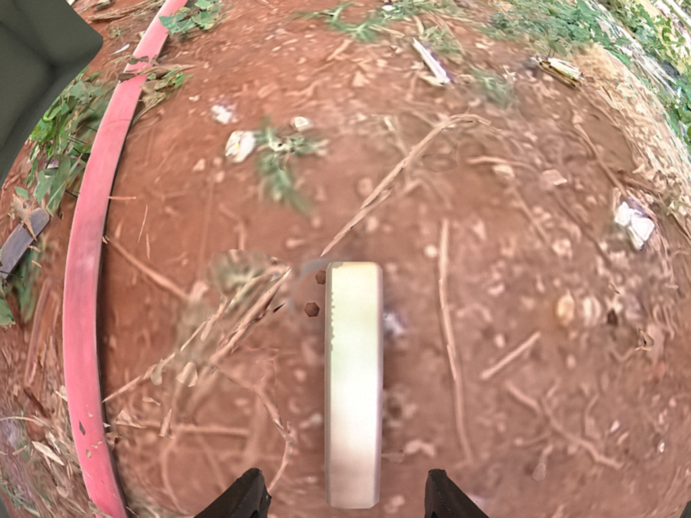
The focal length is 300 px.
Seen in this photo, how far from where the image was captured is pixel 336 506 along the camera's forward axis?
0.094 metres

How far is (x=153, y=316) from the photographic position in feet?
0.515

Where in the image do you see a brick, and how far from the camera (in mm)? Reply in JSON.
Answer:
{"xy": [358, 483], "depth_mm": 97}

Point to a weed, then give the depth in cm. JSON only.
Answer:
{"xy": [64, 168], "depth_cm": 14.6}

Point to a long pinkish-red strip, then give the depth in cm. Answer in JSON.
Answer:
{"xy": [90, 255], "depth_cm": 15.5}

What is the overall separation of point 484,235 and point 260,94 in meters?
0.181

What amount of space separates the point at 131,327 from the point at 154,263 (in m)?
0.048

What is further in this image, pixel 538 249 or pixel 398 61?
pixel 398 61

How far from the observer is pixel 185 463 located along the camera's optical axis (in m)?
0.132

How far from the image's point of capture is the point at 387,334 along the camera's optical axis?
14.9 centimetres

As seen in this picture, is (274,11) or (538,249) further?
(274,11)

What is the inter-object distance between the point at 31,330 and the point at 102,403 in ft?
0.400

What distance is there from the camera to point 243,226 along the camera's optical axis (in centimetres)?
16.6

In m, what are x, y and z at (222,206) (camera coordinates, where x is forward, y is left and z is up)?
(0.169, 0.075, 0.032)

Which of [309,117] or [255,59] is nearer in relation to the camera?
[309,117]

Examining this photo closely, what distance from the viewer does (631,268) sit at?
0.460 ft

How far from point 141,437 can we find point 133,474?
0.035 meters

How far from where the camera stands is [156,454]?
133mm

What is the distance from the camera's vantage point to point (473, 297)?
155 millimetres

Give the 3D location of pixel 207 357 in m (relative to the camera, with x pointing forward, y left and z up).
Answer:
(0.148, 0.077, -0.055)
